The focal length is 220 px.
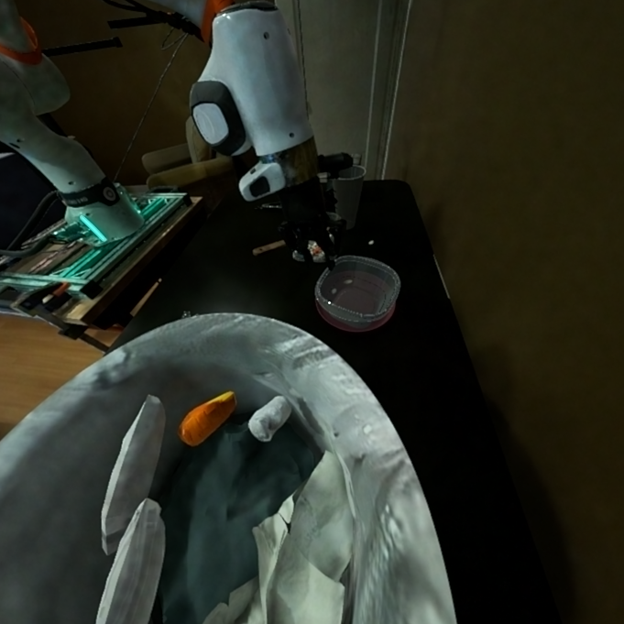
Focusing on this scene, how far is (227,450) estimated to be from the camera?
0.247 m

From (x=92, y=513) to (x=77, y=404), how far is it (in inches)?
3.70

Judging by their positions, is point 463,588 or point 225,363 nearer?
point 225,363

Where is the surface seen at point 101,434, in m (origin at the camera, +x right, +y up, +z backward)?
(-0.178, -0.100, -0.185)

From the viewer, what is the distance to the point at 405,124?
97.1 cm

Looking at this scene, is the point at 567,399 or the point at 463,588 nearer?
the point at 567,399

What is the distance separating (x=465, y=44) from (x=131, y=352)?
2.845 feet

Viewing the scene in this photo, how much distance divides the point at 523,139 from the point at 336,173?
0.272m

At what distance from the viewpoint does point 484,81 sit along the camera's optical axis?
40.3cm

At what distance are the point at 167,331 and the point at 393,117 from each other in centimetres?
169.0

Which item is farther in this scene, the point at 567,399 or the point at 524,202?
the point at 524,202

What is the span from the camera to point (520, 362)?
1.067 ft

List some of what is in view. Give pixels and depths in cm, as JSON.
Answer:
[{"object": "white crumpled paper towel", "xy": [312, 552], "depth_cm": 17.3}, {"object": "white elongated scrap", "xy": [126, 596], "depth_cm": 10.9}, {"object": "clear empty plastic container", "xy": [358, 286], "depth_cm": 54.8}]

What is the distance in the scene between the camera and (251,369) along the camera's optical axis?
22.1 cm

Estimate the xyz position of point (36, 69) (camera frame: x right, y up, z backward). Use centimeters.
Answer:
(-56.2, 49.6, -38.7)

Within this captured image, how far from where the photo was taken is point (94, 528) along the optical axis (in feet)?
0.613

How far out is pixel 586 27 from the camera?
22.9cm

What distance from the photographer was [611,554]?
0.744 feet
